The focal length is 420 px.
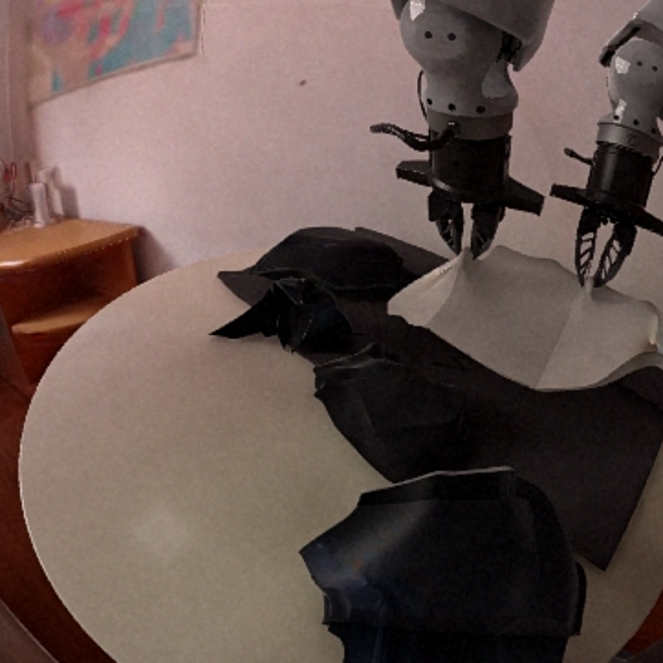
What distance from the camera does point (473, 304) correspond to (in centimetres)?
42.5

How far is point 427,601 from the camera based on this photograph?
0.162 meters

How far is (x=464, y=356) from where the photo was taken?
19.74 inches

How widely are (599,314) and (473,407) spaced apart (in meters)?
0.178

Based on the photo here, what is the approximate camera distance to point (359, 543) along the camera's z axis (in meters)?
0.200

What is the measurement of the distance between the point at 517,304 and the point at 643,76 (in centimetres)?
29.5

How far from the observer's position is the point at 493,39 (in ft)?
0.708

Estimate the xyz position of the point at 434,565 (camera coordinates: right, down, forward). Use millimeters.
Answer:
(49, 111, 175)

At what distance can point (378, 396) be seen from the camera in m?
0.371

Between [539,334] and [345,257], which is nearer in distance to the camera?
[539,334]

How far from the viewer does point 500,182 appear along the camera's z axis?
1.120 feet

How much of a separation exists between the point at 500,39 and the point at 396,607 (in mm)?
341

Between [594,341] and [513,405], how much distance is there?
11.4 centimetres

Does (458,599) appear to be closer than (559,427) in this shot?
Yes

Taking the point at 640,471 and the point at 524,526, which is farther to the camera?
the point at 640,471

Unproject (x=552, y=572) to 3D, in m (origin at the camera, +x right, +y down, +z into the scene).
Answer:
(0.107, 0.116, 0.161)

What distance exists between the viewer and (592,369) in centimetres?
33.0
